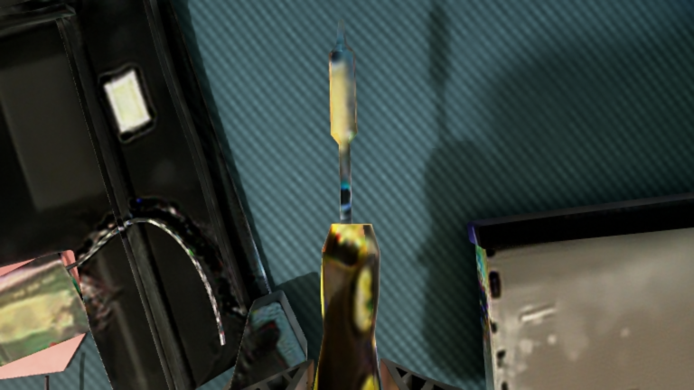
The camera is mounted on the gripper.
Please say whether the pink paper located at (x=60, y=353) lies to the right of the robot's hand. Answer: no
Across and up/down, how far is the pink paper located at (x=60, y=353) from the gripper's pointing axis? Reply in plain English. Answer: It's 12.2 cm left and 1.8 cm down.
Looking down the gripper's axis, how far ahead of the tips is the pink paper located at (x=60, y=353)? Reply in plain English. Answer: 4.5 cm.
